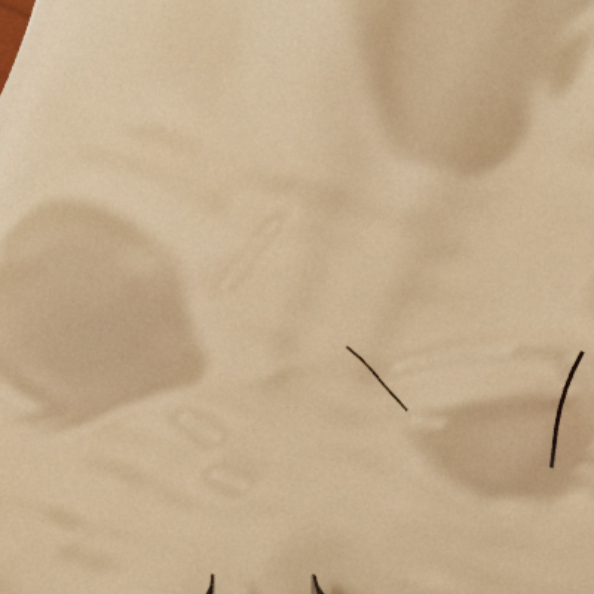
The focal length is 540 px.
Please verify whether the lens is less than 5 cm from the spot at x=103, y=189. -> no
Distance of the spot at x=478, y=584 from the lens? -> Approximately 15.2 cm.
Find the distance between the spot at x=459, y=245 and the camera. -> It's 13.7 cm away.
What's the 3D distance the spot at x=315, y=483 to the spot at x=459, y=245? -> Around 7.0 cm, point to point.
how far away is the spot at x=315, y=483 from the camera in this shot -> I'd estimate 14.2 cm.
